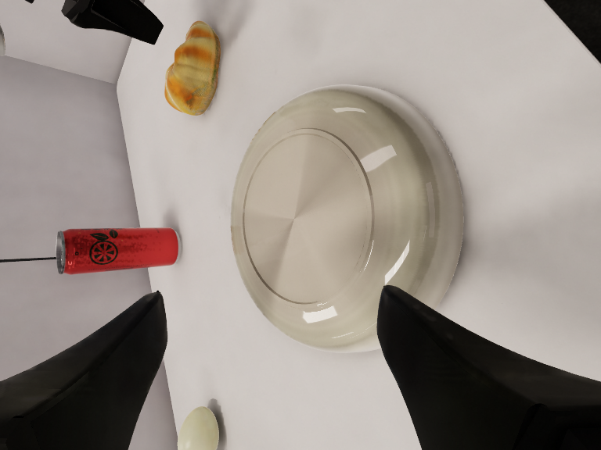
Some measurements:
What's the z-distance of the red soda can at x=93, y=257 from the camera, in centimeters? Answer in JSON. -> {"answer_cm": 35.8}
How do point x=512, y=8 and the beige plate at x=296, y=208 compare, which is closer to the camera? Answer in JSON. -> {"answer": "point x=512, y=8"}
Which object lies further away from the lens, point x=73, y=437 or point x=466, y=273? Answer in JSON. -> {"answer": "point x=466, y=273"}
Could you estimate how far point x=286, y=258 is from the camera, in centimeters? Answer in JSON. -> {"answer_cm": 24.5}
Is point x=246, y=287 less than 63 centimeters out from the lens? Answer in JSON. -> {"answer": true}
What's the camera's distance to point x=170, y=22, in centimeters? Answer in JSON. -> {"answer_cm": 46.4}
